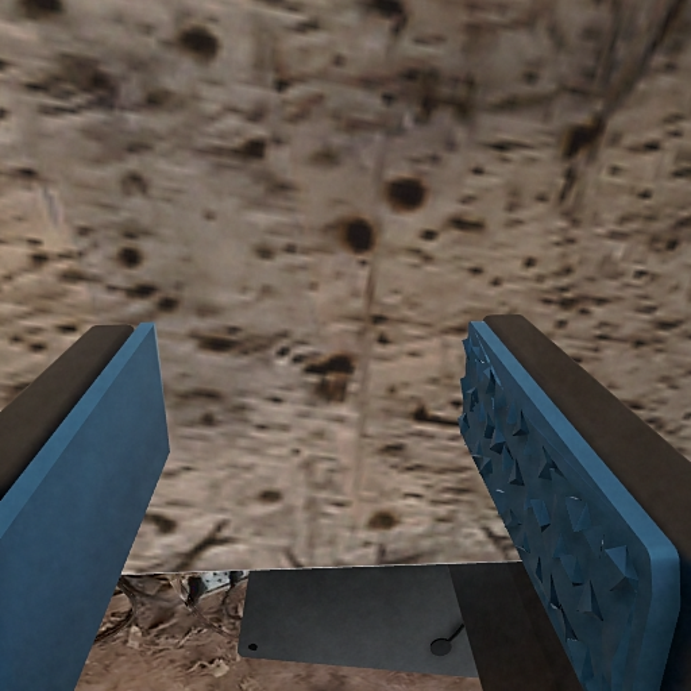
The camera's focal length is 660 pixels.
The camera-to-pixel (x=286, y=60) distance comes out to 6.1 inches.
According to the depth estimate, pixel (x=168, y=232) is 6.6 inches from the camera.
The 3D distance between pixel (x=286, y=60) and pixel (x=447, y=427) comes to 4.3 inches.
